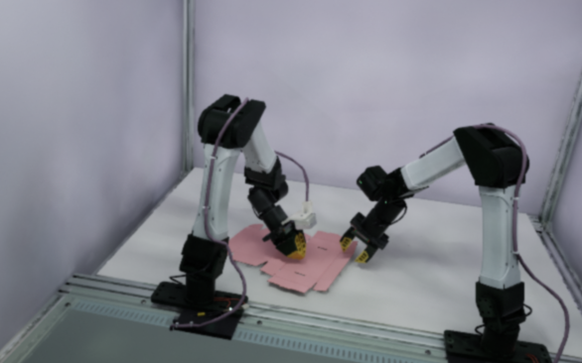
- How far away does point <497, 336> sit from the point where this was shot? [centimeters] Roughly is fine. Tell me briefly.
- That's 105 cm.
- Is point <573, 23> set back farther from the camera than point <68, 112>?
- yep
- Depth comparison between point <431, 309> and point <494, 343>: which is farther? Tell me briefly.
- Point <431, 309> is the farther one.
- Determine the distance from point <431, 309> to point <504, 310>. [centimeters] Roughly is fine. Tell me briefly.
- Around 22 cm, point to point.
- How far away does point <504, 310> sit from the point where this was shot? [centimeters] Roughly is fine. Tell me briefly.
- 102 cm from the camera.
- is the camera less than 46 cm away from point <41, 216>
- nope
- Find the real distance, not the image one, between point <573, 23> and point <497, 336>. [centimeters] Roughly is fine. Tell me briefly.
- Best guess: 100 cm.
